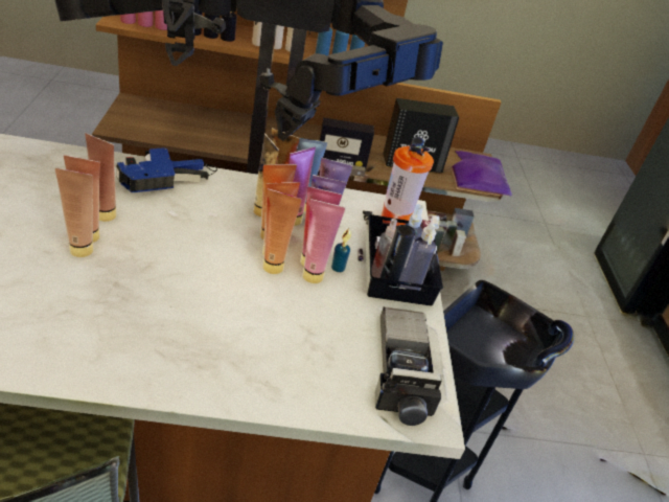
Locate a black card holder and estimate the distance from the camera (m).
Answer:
(396, 397), 1.114 m

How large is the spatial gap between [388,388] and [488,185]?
71.34 inches

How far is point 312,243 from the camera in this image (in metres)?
1.320

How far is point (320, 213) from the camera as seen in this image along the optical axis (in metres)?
1.284

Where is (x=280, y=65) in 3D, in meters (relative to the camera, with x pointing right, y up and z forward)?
(-0.239, 0.823, 2.783)

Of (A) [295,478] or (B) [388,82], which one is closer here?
(B) [388,82]

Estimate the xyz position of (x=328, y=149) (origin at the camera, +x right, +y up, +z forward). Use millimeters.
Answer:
(-24, 427, 2626)

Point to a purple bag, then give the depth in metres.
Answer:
(484, 178), 2.762 metres

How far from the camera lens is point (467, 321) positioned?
5.926 ft

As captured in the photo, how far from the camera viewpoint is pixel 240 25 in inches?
105.18

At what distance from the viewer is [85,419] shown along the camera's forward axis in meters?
1.380

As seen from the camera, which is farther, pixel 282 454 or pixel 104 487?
pixel 282 454

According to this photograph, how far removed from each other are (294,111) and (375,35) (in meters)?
0.253

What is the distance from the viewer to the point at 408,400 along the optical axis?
110.6 cm

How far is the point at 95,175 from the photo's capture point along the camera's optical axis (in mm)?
1261

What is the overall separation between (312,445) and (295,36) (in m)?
1.174

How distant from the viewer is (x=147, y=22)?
8.113 ft

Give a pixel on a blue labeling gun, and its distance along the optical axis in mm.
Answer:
(148, 174), 1508 mm

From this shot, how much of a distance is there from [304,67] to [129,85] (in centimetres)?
180.4

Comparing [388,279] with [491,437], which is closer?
[388,279]
